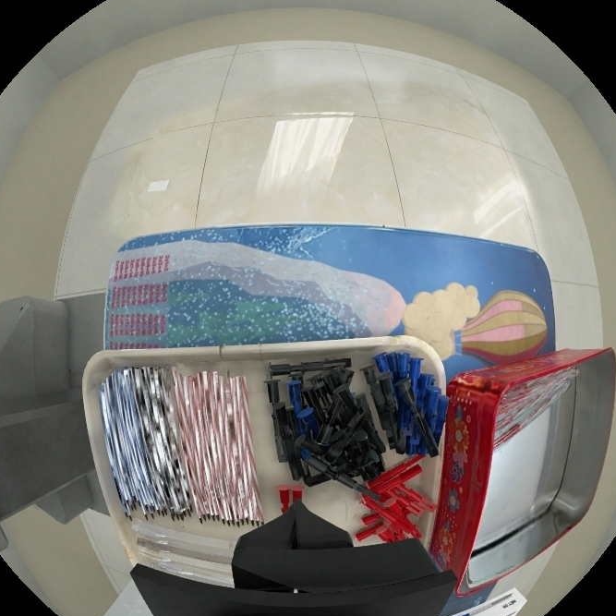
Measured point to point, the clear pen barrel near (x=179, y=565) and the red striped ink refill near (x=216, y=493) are 0.107 m apart.
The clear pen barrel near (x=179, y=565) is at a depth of 0.129 m.
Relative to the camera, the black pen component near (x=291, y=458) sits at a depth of 0.147 m.
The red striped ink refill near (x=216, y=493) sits 0.147 m from the camera.
